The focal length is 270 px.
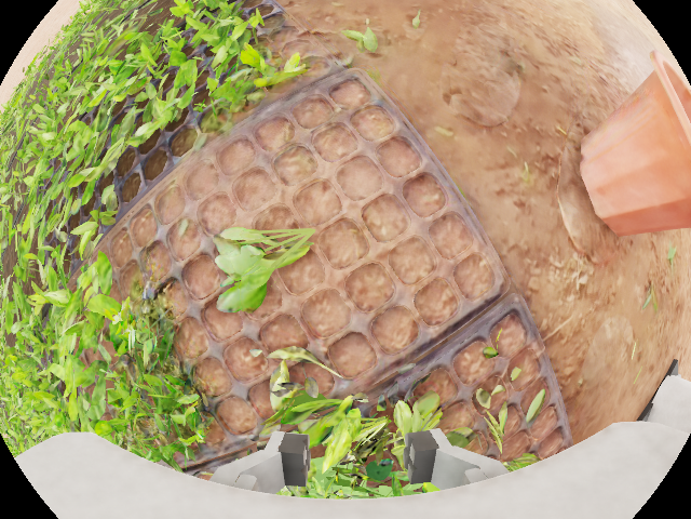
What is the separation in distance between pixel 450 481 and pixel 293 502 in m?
0.06

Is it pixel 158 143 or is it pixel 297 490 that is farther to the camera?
pixel 158 143

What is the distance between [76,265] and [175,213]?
0.655 ft

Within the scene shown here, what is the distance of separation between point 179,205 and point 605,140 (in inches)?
19.41

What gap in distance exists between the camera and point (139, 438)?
16.4 cm

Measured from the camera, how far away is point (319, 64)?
246 millimetres

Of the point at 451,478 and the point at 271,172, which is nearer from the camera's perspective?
the point at 451,478

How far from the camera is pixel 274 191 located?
22.7 cm

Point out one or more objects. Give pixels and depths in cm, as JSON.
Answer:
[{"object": "seedling tray", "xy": [267, 69], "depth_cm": 20.8}, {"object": "long thin leaf", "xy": [307, 358], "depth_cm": 20.8}, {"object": "green cutting", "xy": [254, 287], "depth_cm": 20.5}]

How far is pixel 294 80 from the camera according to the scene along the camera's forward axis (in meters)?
0.24

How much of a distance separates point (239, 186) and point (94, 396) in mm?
279

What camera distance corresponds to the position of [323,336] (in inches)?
8.58

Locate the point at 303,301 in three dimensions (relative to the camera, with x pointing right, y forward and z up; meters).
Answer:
(-0.034, 0.216, -0.034)

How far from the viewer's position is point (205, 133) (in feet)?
0.76

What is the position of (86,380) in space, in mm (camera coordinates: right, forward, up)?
(-256, 155, -119)

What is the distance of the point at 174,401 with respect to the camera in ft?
0.62

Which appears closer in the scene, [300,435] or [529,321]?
[300,435]

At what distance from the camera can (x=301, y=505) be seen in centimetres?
4.2
